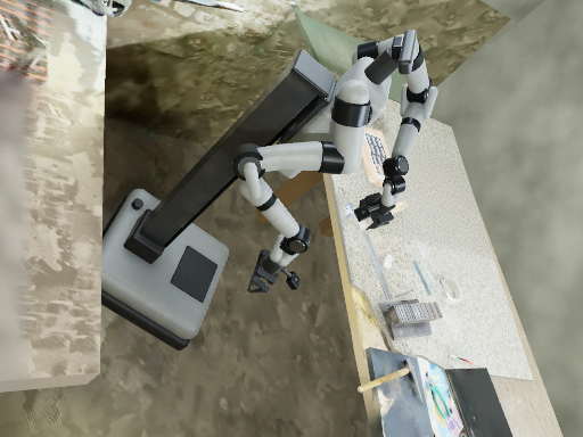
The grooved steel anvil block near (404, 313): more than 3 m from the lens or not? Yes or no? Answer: No.
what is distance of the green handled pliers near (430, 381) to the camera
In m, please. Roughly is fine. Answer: Around 2.1 m.
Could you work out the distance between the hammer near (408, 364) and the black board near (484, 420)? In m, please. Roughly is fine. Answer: Around 0.4 m.
